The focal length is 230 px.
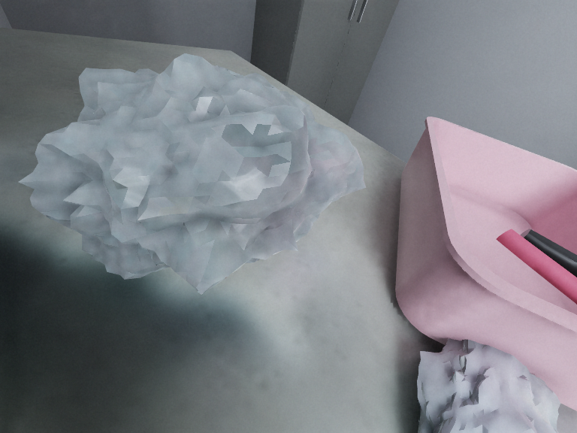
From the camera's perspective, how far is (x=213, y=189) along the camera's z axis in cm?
6.9

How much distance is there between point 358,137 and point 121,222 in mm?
331

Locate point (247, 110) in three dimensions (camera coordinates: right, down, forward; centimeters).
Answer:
(-1.6, -4.2, 9.2)

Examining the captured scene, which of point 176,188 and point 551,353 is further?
point 551,353

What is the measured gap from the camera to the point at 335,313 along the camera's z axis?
0.139 m

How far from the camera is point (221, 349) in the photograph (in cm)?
11.2

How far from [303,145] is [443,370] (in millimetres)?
125

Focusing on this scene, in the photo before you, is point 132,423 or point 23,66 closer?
point 132,423

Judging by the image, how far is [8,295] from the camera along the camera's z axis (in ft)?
0.356

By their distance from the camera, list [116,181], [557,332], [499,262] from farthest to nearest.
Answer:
1. [499,262]
2. [557,332]
3. [116,181]

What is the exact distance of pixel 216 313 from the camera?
12.4 centimetres

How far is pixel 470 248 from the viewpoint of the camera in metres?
0.208

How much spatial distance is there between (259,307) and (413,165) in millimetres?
205

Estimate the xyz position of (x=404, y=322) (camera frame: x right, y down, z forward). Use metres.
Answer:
(0.074, 0.067, 0.146)

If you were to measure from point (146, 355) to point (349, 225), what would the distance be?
0.161 metres

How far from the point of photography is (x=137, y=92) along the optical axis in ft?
0.284

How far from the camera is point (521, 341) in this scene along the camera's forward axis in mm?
106

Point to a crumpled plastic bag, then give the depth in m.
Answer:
[188,134], 0.074 m
